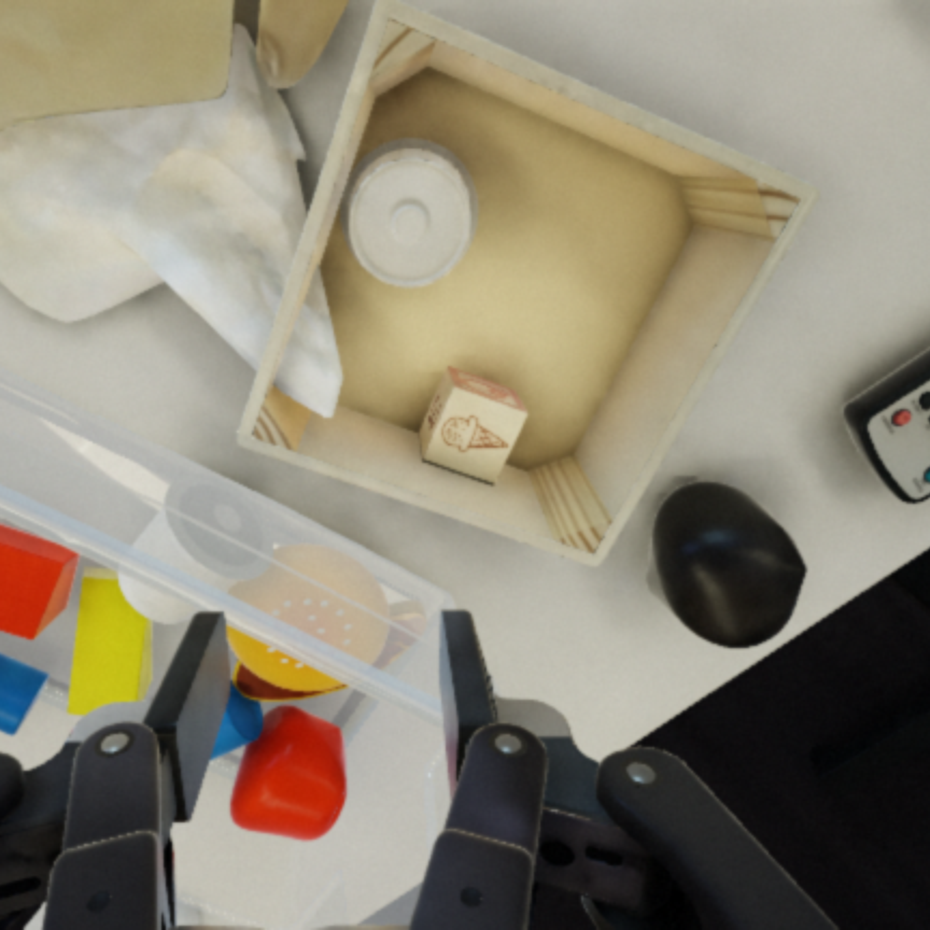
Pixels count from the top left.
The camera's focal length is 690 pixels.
Does the width of the red rounded toy at (304, 767) exceed 1 inch? (yes/no) Yes.
Need depth of the blue block at (3, 700) from the camera. (in inches) 12.0 inches.
